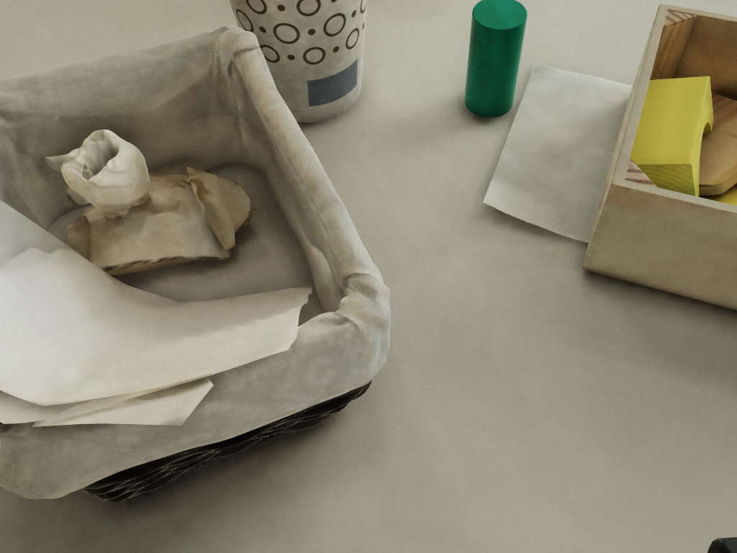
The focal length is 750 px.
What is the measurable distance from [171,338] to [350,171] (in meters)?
0.163

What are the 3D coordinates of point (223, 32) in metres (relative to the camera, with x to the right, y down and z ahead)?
(-0.065, -0.110, 0.337)

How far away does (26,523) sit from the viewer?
0.992ft

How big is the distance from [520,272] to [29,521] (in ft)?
0.799

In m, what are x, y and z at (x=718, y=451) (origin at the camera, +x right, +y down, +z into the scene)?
(0.146, 0.073, 0.310)

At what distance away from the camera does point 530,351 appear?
341mm

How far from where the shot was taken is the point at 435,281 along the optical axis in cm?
36.5

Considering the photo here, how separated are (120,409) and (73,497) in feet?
0.382

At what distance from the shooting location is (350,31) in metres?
0.389

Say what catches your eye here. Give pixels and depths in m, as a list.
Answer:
- beige crumpled paper (225, 218): 0.349 m

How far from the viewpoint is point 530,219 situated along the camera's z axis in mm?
378

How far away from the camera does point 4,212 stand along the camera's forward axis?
295mm

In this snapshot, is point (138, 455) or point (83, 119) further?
point (83, 119)

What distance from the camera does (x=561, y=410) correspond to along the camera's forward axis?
32.3 cm

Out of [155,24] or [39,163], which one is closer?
[39,163]

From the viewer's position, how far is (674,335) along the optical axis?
34.3 cm

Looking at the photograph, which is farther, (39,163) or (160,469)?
(39,163)

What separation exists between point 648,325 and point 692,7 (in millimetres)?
253
